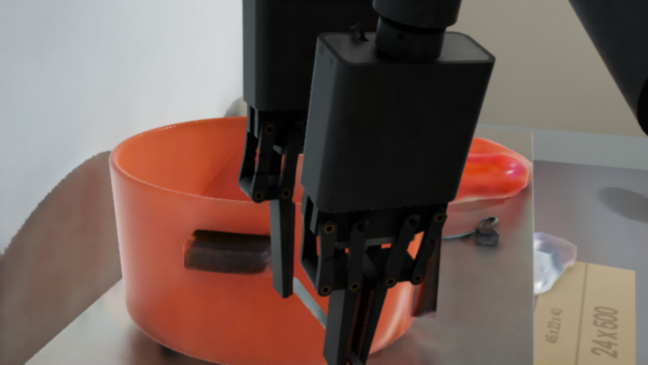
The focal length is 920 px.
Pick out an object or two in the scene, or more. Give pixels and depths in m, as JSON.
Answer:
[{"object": "power cord", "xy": [487, 231], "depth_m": 1.540}]

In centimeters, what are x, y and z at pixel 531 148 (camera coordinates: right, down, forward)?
(49.9, -8.2, 220.5)

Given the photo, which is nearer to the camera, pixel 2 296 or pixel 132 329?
pixel 2 296

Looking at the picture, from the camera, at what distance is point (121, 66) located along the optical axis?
4.175 ft

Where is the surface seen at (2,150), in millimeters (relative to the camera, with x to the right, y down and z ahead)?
(-349, -34, 995)

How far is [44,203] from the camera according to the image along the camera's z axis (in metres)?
1.096

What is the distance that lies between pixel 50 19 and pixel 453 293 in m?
0.672

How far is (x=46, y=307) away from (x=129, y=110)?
32.4 centimetres

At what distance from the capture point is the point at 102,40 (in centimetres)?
120.8

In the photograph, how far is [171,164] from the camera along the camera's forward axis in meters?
1.303

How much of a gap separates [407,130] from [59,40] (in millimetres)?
702

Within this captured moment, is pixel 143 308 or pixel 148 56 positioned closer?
pixel 143 308

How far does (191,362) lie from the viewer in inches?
43.38

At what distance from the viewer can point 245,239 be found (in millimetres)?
967

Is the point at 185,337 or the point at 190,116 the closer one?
the point at 185,337

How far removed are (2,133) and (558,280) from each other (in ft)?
5.542

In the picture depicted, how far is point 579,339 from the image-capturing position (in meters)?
2.029

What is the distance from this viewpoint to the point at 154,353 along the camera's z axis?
1119mm
